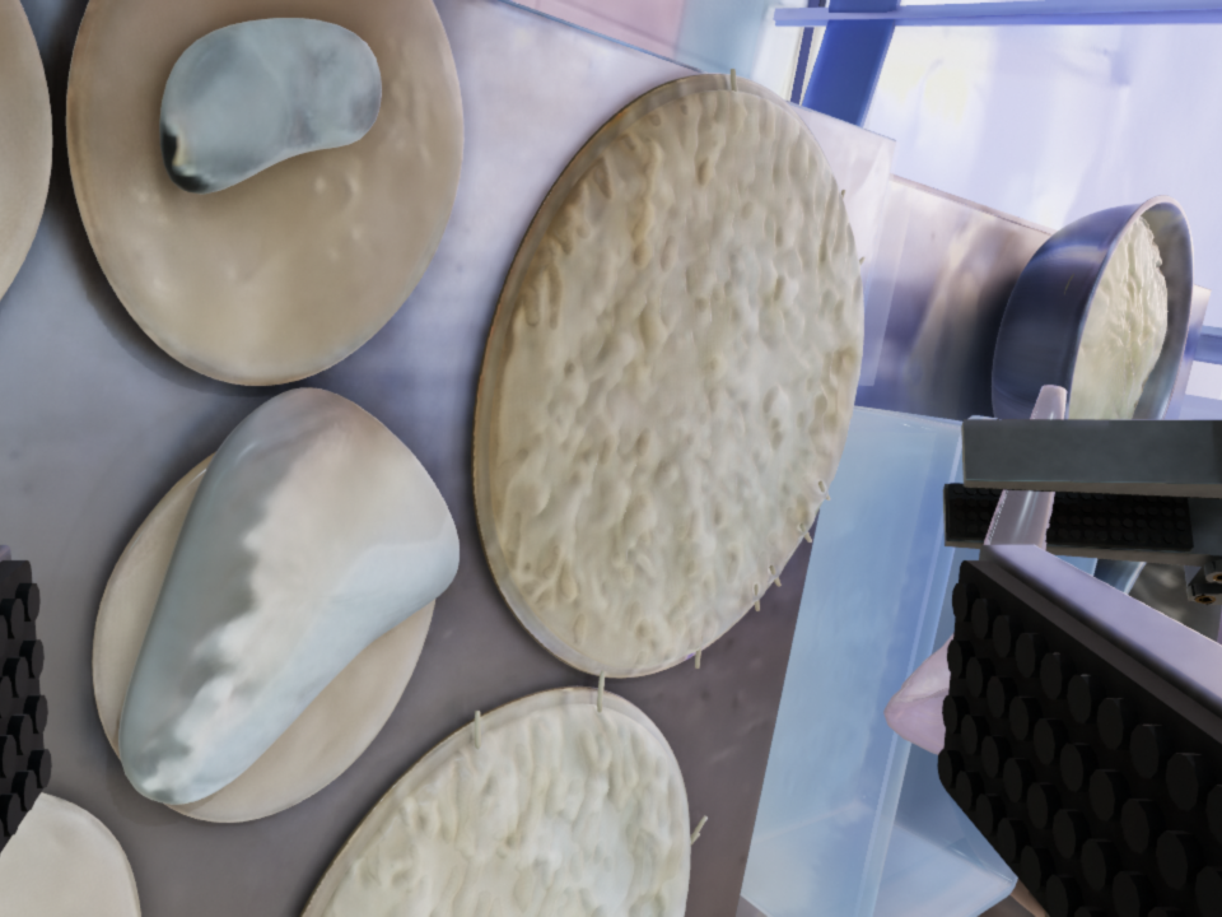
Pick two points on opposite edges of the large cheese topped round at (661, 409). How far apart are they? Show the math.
Physical size ≈ 28.0 cm
Edge pixels: (595, 675), (744, 77)
Size in pixels = √((744 - 595)² + (675 - 77)²) = 616 px
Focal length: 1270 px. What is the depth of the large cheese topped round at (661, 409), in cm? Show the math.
Distance = focal length × physical size / size in pixels = 1270 × 28.0 / 616 = 57.7 cm
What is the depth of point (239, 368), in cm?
41.8
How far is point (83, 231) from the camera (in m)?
0.379
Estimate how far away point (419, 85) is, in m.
0.441
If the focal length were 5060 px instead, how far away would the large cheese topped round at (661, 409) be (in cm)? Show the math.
Distance = focal length × physical size / size in pixels = 5060 × 28.0 / 616 = 230.0 cm
